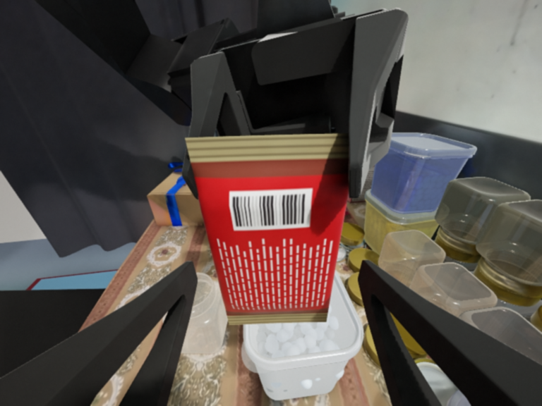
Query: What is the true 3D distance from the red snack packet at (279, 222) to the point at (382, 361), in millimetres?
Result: about 68 mm
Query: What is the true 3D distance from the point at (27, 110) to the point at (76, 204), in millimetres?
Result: about 367 mm
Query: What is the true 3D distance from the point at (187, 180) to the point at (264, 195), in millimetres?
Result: about 31 mm
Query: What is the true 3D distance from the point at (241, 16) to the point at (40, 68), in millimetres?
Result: about 654 mm
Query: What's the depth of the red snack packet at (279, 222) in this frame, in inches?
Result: about 3.7 in
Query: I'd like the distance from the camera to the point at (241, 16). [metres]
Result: about 0.680 m
